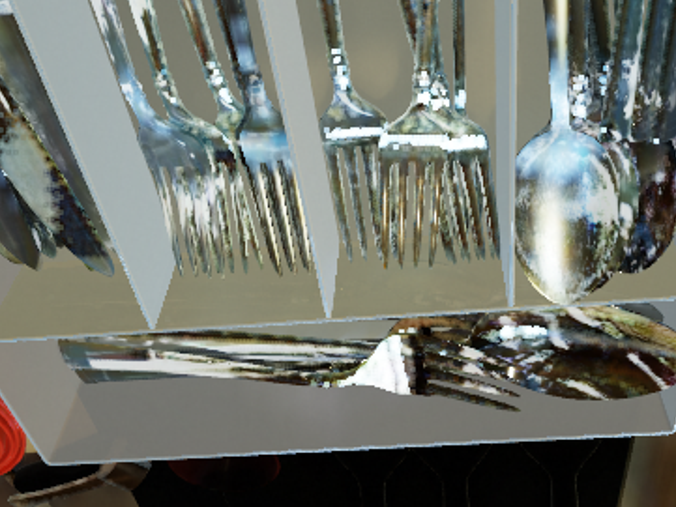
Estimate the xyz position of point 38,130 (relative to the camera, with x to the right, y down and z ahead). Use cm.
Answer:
(-10.7, -4.4, 29.2)

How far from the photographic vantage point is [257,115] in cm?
28.5

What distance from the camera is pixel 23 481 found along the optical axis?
46.1cm

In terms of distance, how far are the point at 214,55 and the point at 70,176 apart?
0.257 feet

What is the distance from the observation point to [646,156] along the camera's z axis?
28.3 centimetres

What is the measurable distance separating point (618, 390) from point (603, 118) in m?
0.124

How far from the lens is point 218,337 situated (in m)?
0.366

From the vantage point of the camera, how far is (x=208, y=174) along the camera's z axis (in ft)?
1.030

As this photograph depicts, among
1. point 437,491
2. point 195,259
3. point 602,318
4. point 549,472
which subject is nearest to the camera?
point 602,318

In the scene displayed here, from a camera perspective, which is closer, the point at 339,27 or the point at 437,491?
the point at 339,27

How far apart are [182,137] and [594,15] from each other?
15.2 centimetres

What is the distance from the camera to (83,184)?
30.9cm

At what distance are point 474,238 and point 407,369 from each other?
65 mm

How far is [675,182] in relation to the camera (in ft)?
0.925

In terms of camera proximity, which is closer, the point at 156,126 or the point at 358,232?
the point at 156,126

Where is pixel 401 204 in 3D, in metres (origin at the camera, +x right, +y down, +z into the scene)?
(0.024, -0.018, 0.302)

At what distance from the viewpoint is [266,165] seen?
1.012 feet
